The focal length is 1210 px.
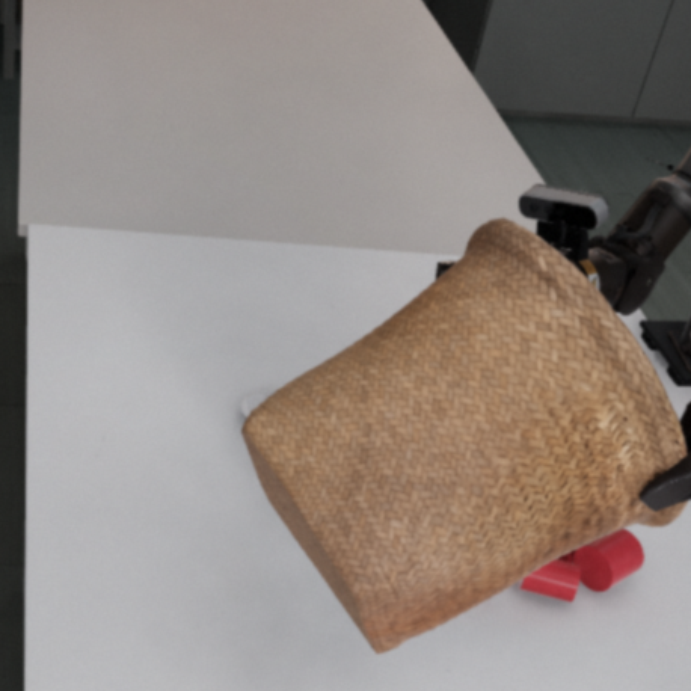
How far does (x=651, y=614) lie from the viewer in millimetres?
1128

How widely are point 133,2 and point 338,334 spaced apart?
1.032 metres

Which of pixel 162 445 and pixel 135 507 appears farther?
pixel 162 445

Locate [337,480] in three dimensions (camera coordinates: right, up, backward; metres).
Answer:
(-0.005, -0.089, -0.792)

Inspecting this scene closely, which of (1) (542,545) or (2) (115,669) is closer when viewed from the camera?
(1) (542,545)

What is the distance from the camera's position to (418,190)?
5.785 ft

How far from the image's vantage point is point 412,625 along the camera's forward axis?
84.2 cm

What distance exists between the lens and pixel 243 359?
133.9 centimetres

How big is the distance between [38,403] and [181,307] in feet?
0.810

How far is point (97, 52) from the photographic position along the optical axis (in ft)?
6.438

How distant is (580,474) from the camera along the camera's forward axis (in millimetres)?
792

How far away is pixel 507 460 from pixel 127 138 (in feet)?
3.626

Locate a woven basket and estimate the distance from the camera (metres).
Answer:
(540, 441), 0.782 metres

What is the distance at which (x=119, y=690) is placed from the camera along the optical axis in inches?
37.20

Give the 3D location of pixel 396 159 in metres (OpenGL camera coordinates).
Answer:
(0.076, 0.281, -1.836)

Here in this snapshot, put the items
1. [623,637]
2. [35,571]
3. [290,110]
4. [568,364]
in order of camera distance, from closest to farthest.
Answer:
[568,364] → [35,571] → [623,637] → [290,110]

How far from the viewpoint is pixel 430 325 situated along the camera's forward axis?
32.60 inches

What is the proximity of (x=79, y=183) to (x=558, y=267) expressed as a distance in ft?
3.140
